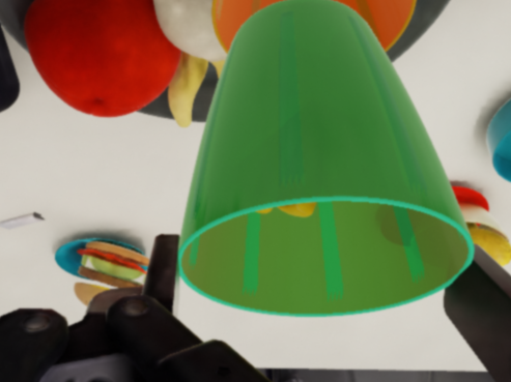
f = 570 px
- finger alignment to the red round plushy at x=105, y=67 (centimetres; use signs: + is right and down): (-8.0, -3.9)
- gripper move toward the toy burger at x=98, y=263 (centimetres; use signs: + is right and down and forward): (-13.4, 17.5, 33.8)
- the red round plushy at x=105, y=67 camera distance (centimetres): 28.0
